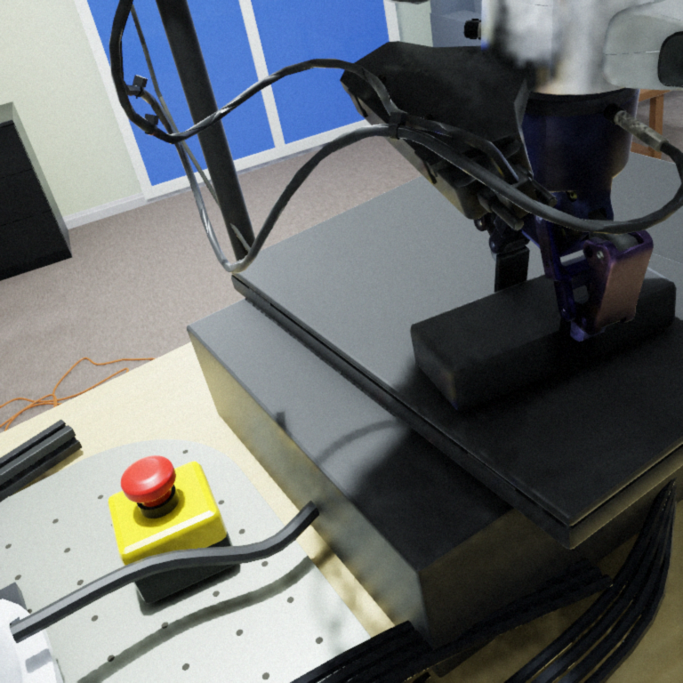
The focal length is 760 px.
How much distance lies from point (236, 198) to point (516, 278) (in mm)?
326

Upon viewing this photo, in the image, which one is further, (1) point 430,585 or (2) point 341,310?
(2) point 341,310

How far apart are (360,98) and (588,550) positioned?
32.2 cm

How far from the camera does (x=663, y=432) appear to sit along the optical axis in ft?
1.38

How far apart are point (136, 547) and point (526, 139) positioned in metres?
0.36

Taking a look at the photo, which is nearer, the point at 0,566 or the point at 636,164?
the point at 0,566

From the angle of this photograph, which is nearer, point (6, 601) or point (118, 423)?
point (6, 601)

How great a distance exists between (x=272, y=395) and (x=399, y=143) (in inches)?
10.00

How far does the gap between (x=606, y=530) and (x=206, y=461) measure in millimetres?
337

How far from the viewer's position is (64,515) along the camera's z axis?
25.45 inches

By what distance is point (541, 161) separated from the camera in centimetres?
38.2

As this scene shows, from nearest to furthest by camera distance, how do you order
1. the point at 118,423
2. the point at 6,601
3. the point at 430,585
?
1. the point at 430,585
2. the point at 6,601
3. the point at 118,423

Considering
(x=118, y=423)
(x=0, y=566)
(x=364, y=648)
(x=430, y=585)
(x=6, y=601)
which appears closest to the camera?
(x=430, y=585)

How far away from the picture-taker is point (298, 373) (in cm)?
58.0

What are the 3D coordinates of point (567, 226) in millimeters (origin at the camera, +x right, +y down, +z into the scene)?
(85, -43, 288)

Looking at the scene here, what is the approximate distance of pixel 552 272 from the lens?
0.43 metres

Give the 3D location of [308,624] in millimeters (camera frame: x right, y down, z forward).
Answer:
(-22, 190, 512)

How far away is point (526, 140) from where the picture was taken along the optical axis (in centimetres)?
37.9

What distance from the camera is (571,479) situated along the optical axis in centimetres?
40.7

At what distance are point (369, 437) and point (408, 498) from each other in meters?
0.06

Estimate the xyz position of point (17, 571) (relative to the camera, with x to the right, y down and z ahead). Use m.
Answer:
(-0.257, 0.182, 0.604)

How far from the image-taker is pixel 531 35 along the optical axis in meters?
0.34

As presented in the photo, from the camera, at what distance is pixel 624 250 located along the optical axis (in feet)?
1.25
